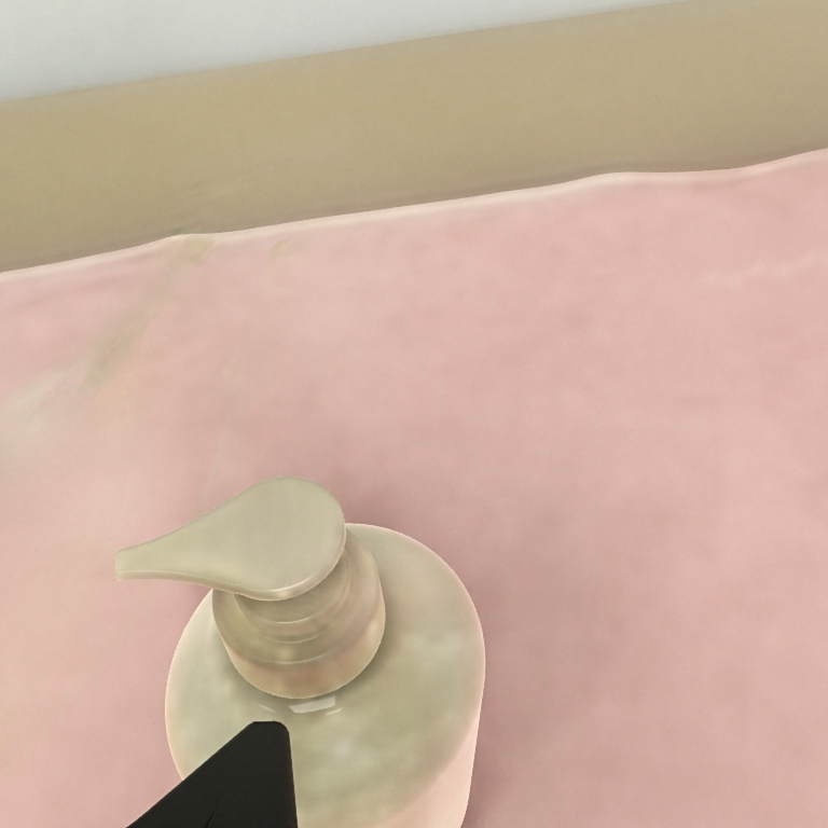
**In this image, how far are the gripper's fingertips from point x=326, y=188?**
40.3 cm

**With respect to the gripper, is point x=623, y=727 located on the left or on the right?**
right

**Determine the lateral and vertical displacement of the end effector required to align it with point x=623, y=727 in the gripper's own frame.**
8.8 cm to the right, 11.9 cm down

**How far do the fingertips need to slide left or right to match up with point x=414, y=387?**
1.8 cm to the right

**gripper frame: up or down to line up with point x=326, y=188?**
up

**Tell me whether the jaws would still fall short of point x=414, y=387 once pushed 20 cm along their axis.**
yes

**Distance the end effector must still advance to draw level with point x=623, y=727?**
16.1 cm

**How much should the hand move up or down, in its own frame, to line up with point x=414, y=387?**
3.8 cm down

